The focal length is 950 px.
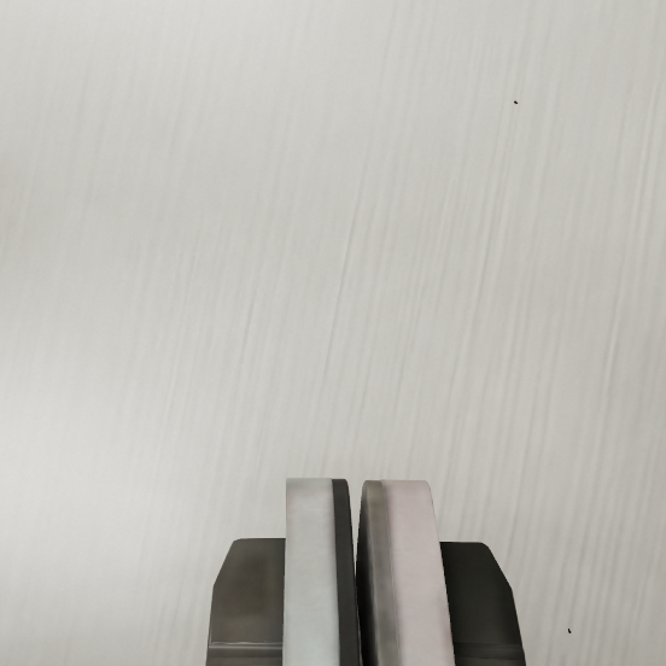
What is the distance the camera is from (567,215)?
0.280 metres

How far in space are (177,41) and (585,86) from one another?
0.398 feet

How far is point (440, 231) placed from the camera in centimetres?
27.8

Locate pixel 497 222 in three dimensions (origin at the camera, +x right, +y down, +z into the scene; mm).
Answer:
(48, -32, 279)

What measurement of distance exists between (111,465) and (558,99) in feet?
0.552

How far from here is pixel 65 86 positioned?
277mm

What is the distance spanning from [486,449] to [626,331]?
0.053m

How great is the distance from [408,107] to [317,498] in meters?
0.204

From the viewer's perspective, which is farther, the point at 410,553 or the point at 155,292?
the point at 155,292

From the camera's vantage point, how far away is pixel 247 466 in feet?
0.895

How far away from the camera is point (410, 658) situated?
0.269 feet

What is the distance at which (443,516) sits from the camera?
0.898ft

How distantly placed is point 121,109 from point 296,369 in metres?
0.093

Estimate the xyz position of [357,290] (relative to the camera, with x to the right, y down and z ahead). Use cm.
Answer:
(0.7, -1.2, 27.7)

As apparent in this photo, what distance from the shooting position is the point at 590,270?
0.915 ft

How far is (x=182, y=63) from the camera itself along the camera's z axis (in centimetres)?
27.9

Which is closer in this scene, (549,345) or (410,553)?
(410,553)

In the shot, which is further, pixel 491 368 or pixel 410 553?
pixel 491 368

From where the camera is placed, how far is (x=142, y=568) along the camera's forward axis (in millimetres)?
270

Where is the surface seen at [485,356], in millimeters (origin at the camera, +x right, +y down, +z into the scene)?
(44, 7, 277)

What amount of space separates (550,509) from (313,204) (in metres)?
0.111
